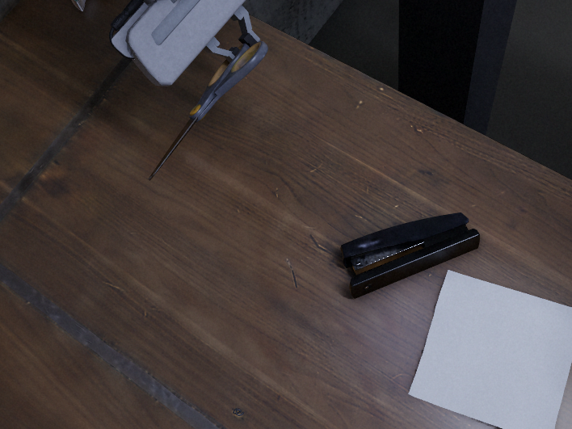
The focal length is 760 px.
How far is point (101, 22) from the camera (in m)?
1.105
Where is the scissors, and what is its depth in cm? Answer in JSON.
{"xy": [234, 69], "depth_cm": 83.8}
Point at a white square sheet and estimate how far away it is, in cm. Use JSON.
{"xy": [509, 383], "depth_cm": 80.5}
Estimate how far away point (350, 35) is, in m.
2.043
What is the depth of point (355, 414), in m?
0.825
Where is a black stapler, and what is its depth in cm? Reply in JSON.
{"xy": [453, 241], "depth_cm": 84.0}
